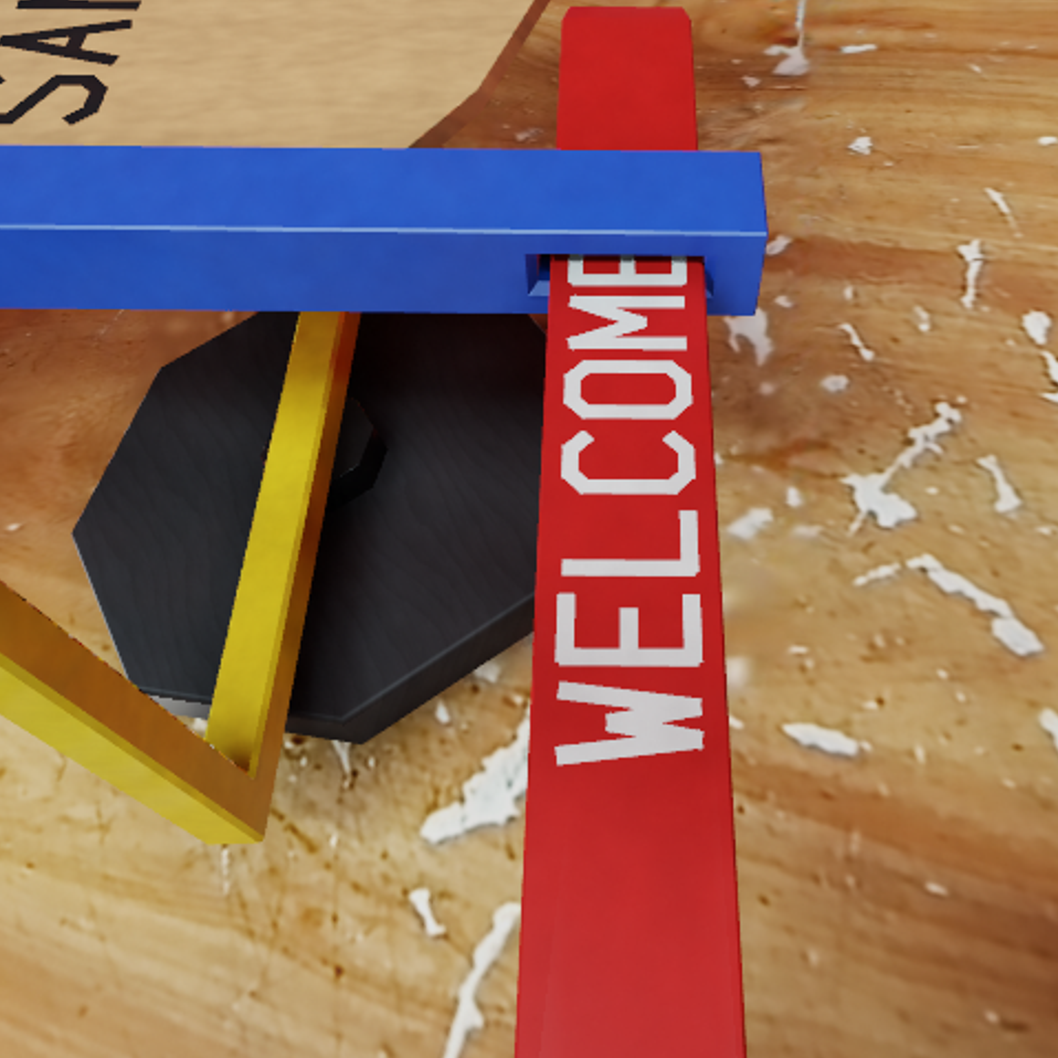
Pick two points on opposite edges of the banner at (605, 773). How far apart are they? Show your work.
True span ≈ 1.8 cm
Endpoints: (528, 773), (731, 773)
Span in pixels = 731 - 528 = 203 px
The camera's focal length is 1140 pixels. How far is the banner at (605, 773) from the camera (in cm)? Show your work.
Distance from the camera = focal length · true span / span in pixels = 1140 · 1.8 / 203 = 10.1 cm
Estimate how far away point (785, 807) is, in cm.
22.6
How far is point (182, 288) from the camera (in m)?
0.136
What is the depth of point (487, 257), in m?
0.131
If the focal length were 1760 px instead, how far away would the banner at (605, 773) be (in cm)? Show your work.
Distance from the camera = focal length · true span / span in pixels = 1760 · 1.8 / 203 = 15.6 cm
